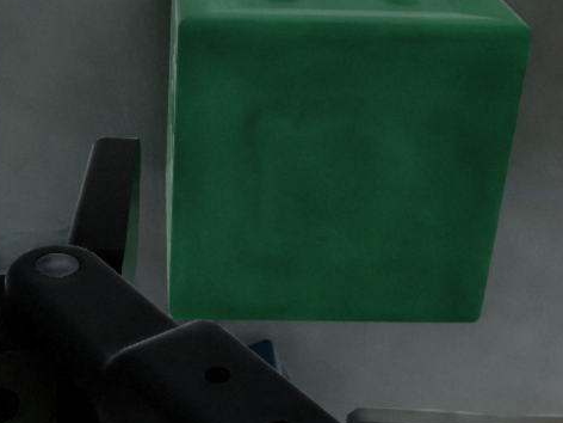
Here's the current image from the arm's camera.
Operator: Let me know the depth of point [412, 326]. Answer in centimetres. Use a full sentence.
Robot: The depth of point [412, 326] is 25.0 cm.
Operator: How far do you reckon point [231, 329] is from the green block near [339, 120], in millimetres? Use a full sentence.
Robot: The real-world distance between point [231, 329] and the green block near [339, 120] is approximately 96 mm.
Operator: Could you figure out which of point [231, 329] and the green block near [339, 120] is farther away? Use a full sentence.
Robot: Between the green block near [339, 120] and point [231, 329], the one that lies farther from the camera is point [231, 329].
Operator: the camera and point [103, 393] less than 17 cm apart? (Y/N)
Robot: Y.
